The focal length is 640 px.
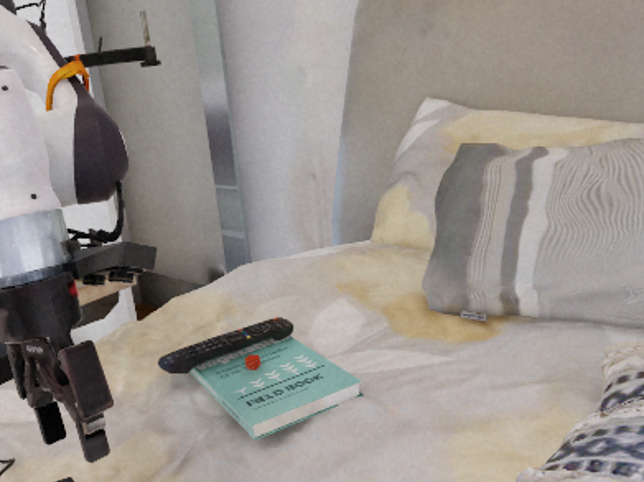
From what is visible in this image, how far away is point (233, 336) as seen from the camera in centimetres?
95.7

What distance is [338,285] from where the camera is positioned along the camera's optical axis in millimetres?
1273

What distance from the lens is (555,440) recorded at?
787mm

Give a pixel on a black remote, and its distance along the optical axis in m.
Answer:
(242, 336), 0.954 m

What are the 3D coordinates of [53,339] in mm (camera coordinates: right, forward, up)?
(-224, 497, -82)

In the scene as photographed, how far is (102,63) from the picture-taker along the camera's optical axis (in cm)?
115.9

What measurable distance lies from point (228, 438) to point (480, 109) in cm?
107.6

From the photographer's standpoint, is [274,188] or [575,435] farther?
[274,188]

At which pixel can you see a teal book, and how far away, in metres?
[298, 375], 0.862 metres

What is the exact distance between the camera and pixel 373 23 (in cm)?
176.8

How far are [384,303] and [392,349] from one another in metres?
0.16

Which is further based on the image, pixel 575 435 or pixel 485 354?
pixel 485 354

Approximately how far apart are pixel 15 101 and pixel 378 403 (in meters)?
0.57

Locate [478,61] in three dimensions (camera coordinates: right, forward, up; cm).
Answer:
(34.7, 158.6, 41.1)

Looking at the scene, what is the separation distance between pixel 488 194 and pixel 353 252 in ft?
1.13

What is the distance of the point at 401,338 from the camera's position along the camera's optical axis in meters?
1.06

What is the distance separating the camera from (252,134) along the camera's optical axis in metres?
2.29

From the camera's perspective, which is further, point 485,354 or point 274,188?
point 274,188

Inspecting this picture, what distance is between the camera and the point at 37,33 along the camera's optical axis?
675 millimetres
